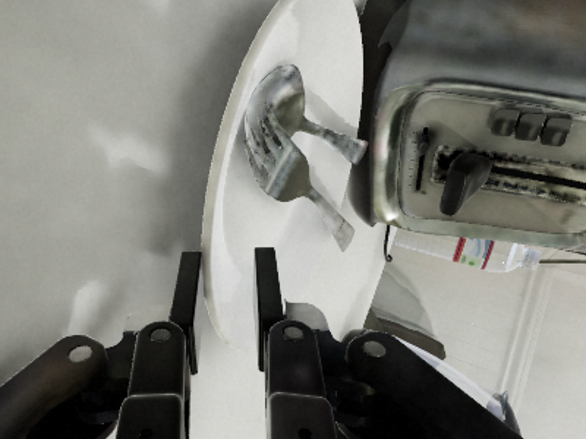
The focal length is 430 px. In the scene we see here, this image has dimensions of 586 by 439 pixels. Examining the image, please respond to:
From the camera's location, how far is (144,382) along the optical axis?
3.43 inches

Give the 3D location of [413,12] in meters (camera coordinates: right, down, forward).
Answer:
(0.068, -0.121, 0.267)

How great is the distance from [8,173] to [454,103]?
246 mm

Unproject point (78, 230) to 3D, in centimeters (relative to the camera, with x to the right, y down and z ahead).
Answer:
(-5.8, 0.3, 10.9)

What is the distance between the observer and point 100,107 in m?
0.11

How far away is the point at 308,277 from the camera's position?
10.59 inches

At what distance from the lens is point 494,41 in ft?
0.82

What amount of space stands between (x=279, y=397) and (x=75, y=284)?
0.222 ft

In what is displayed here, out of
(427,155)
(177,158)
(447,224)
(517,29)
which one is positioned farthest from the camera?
(447,224)

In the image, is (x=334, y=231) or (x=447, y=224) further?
(x=447, y=224)

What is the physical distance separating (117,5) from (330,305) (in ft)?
1.24

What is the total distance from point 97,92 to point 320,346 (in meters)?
0.09

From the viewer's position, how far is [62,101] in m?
0.10

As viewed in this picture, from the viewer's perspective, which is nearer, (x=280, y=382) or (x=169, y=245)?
(x=280, y=382)

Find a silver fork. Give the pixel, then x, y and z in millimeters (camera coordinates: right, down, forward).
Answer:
[286,185], at (-4, -16, 211)

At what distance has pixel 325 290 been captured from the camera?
1.337 feet

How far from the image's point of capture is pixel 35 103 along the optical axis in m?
0.09

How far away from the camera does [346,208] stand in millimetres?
392
